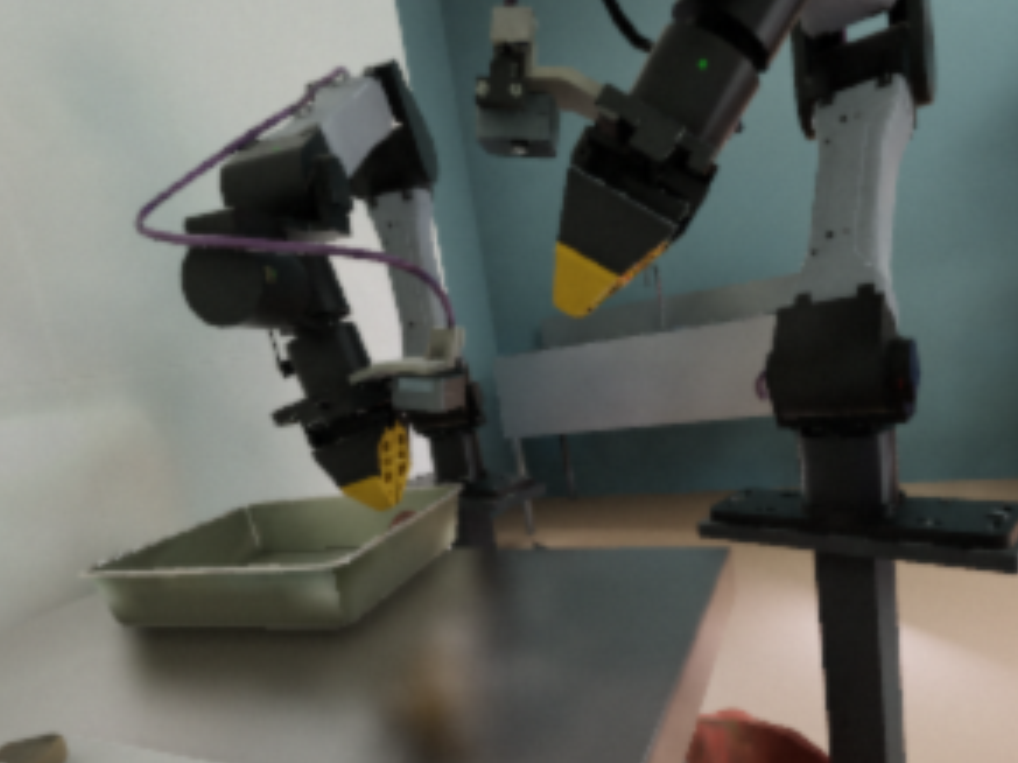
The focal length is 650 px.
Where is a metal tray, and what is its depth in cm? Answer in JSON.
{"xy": [323, 579], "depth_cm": 43.6}
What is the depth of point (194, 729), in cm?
35.3
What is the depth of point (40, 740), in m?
0.289
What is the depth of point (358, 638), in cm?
43.6
